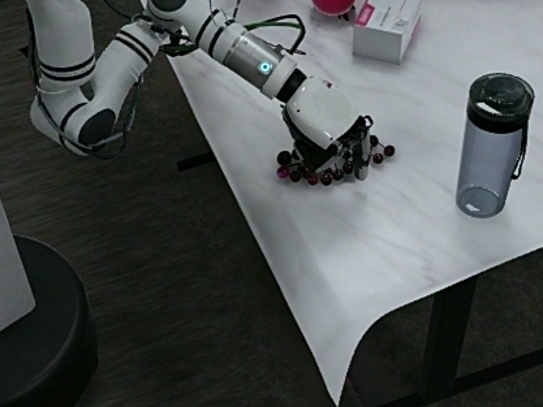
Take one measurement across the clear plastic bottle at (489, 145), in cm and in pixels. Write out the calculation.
Actual size ≈ 8.0 cm
Edge pixels: (462, 141), (525, 151)
Apparent size = √((525 - 462)² + (151 - 141)²) = 64 px
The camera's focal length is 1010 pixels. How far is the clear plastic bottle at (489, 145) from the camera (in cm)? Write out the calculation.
Depth = focal length × actual size / apparent size = 1010 × 8.0 / 64 = 126.2 cm
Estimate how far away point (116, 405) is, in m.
2.102
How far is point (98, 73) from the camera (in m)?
1.341
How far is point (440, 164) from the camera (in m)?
1.474
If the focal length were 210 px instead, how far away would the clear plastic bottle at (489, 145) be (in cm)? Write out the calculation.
Depth = focal length × actual size / apparent size = 210 × 8.0 / 64 = 26.2 cm
